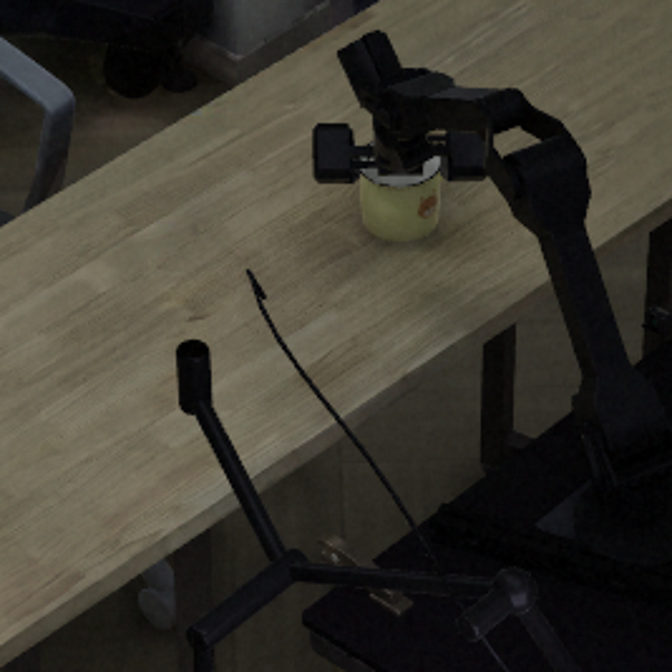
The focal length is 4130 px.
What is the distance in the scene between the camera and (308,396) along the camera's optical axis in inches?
174.11

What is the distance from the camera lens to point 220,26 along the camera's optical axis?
5.99 m

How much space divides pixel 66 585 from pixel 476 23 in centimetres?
107.0

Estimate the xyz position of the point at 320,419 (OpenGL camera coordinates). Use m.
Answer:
(-0.016, -0.088, -4.393)

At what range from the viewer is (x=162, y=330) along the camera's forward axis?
177.68 inches

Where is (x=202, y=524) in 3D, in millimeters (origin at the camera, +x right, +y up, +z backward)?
(-139, -197, -4297)

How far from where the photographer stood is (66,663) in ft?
16.76

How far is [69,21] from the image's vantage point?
228.11 inches

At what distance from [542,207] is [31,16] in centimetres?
192.2

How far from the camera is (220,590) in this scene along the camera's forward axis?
5.20 m

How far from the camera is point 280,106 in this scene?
4.83 m

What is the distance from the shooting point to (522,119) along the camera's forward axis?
4078 mm

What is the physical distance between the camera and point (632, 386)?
13.279 feet

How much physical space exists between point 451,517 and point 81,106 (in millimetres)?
2002

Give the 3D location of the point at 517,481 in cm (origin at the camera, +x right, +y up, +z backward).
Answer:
(18.4, -14.9, -419.8)
